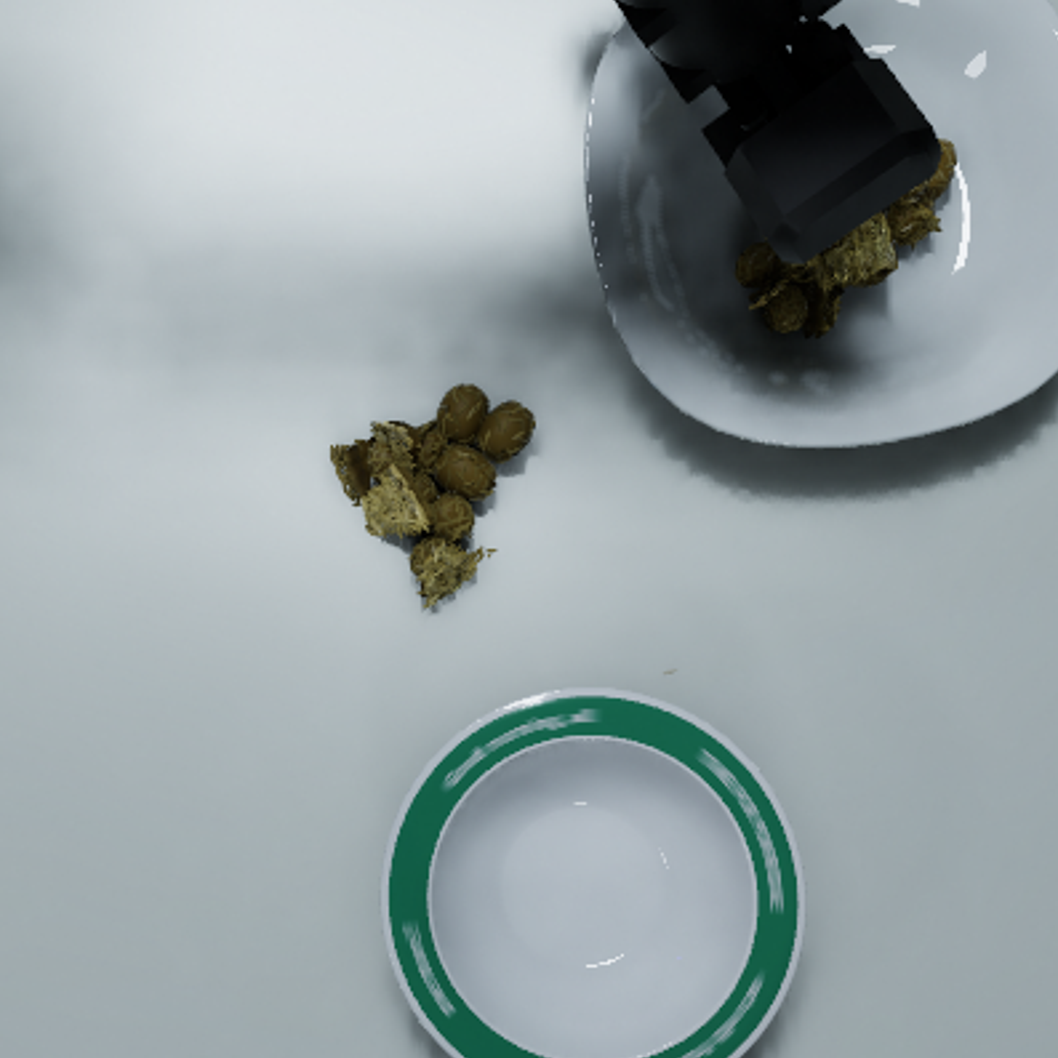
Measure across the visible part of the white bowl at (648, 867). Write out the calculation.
Physical size ≈ 16.7 cm
Edge pixels: (381, 900), (806, 900)
Size in pixels = 806 - 381 = 425 px
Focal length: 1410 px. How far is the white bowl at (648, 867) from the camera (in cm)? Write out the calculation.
Distance from the camera = focal length · physical size / size in pixels = 1410 · 16.7 / 425 = 55.4 cm
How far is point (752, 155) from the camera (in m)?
0.488
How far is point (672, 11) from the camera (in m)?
0.466
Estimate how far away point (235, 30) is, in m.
0.640
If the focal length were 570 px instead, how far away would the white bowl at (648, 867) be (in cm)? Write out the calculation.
Distance from the camera = focal length · physical size / size in pixels = 570 · 16.7 / 425 = 22.4 cm
